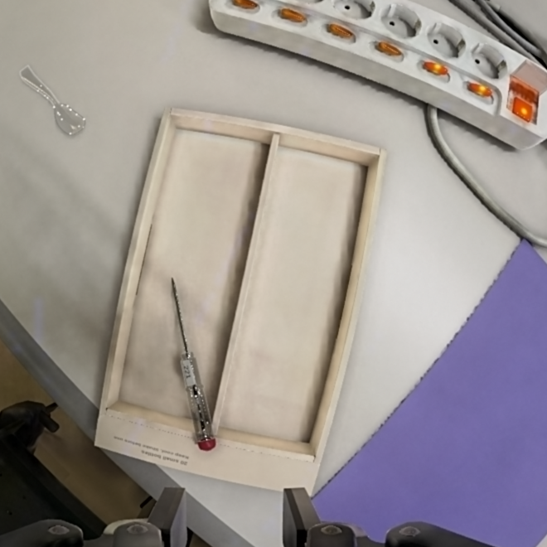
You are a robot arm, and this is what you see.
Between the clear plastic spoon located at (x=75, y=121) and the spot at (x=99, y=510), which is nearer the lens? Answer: The clear plastic spoon located at (x=75, y=121)
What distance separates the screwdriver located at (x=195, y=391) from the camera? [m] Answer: Around 0.315 metres
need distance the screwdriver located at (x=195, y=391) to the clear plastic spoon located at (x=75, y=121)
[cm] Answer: Around 26.5 centimetres
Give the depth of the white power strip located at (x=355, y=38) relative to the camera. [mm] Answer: Around 320 millimetres
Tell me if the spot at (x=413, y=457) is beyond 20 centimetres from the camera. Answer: Yes
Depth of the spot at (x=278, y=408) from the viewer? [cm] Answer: Around 34.6 centimetres
